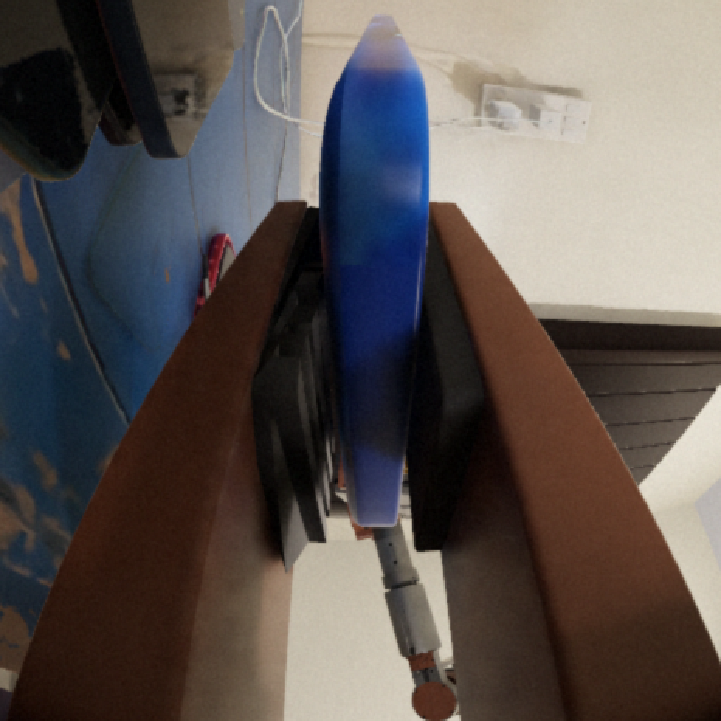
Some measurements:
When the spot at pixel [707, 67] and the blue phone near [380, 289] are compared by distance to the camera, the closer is the blue phone near [380, 289].
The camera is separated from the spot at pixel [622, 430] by one hundred seventeen centimetres.
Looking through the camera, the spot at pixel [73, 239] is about fourteen centimetres away.
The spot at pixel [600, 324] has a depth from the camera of one hundred centimetres.
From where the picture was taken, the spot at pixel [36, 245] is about twelve centimetres away.
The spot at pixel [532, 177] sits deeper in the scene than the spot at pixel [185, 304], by forty-nine centimetres.
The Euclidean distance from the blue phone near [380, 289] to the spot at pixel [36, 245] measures fourteen centimetres.
